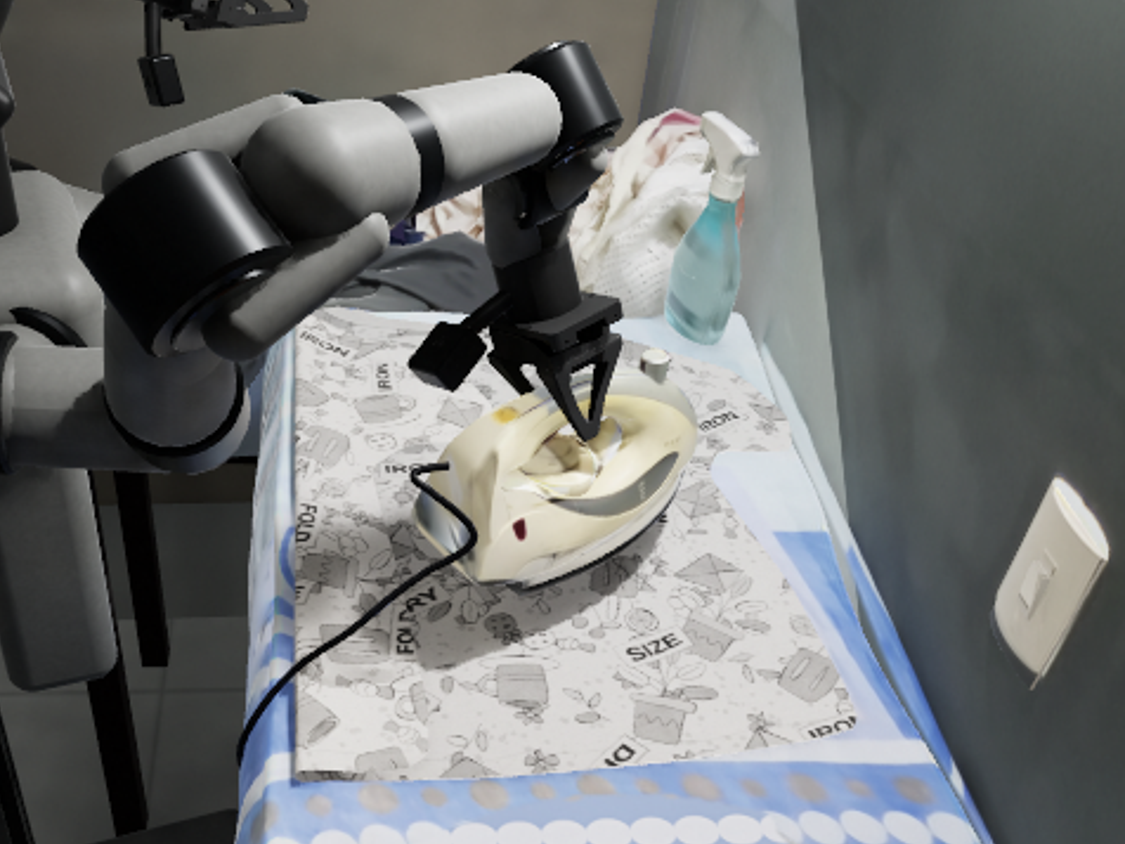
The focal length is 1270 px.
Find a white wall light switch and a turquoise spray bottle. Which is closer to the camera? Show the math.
White wall light switch: pixel (1026, 644), depth: about 84.7 cm
Turquoise spray bottle: pixel (705, 261), depth: about 129.2 cm
Depths: 84.7 < 129.2
Closer: white wall light switch
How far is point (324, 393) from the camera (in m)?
1.21
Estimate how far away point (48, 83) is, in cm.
166.7
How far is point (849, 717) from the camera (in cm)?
95.9
